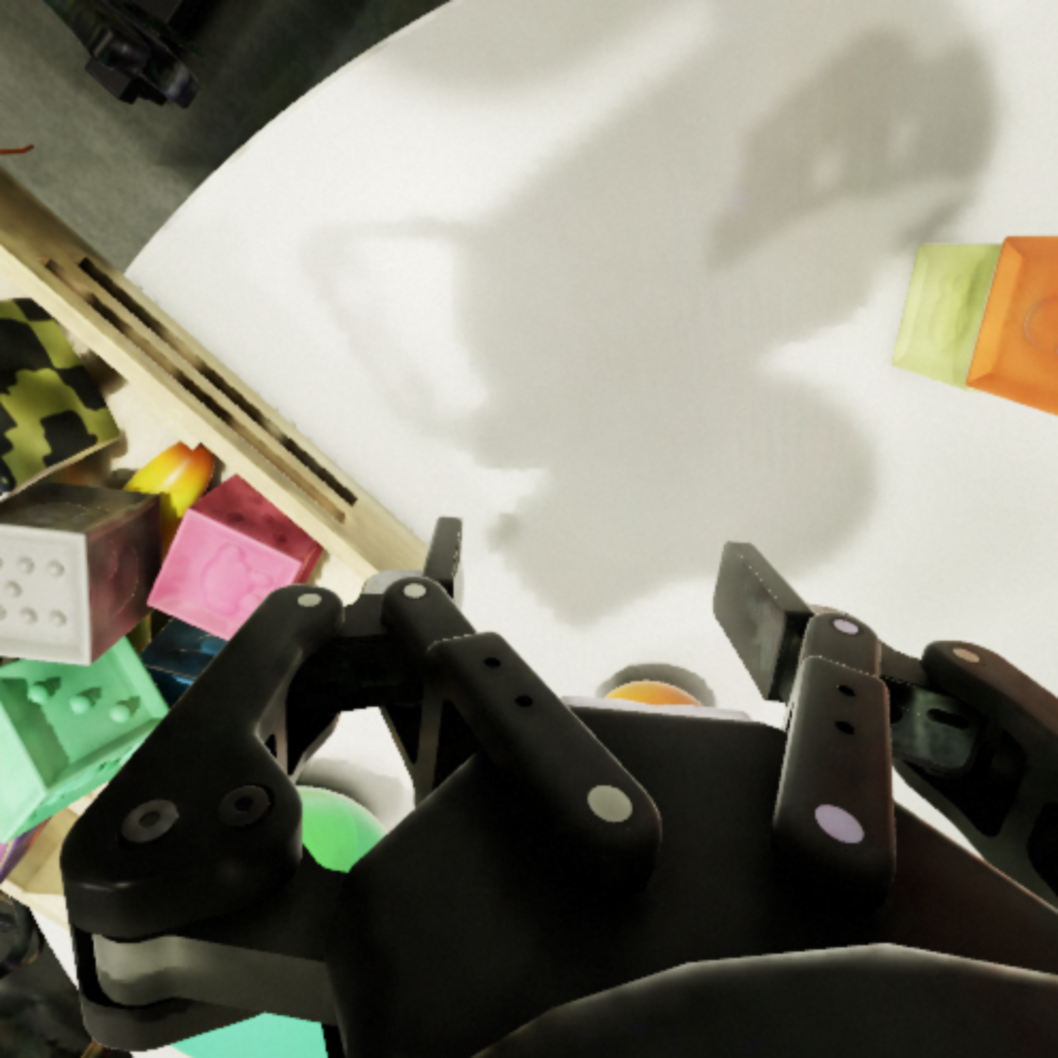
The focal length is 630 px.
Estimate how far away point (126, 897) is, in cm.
6.2
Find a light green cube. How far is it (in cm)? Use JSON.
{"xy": [952, 322], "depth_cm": 24.8}
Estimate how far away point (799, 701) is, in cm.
9.1
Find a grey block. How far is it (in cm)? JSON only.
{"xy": [79, 546], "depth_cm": 23.4}
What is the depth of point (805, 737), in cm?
8.2
